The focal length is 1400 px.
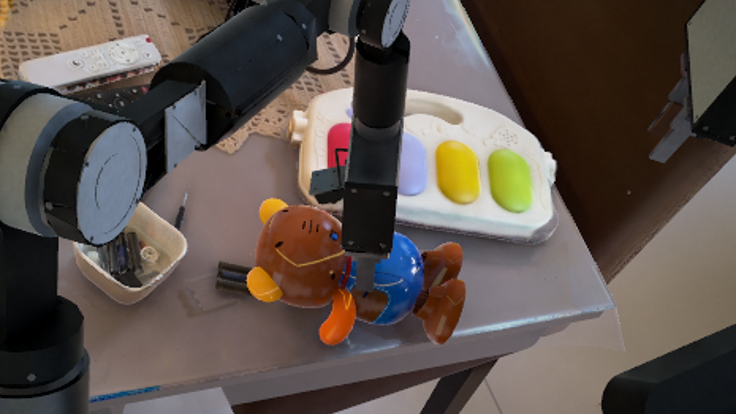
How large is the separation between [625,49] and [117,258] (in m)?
0.697

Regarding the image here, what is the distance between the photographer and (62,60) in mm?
1417

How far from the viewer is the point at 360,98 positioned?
112.1 centimetres

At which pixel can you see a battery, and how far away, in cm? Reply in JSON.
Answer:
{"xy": [130, 236], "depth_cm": 131.8}

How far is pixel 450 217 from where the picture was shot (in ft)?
4.679

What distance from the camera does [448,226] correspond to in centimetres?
143.7

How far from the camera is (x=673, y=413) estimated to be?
901 mm

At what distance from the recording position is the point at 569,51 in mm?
1739

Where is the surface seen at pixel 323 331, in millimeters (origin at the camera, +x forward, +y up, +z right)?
(1307, -116, -41)

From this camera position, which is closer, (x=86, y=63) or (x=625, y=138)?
(x=86, y=63)

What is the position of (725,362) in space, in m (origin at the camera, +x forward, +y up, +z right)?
(0.926, -0.103, 0.237)

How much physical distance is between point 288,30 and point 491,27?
2.979 ft

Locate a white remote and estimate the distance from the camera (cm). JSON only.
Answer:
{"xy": [70, 79], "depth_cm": 140.5}

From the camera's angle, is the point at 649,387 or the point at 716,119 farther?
the point at 716,119

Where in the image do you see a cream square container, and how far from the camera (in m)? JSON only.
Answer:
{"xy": [165, 233], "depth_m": 1.309}

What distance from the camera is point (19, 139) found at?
78.5cm

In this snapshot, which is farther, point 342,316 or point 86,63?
point 86,63

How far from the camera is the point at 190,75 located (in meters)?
0.883

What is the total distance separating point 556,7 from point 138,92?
0.586 m

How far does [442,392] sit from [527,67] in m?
0.478
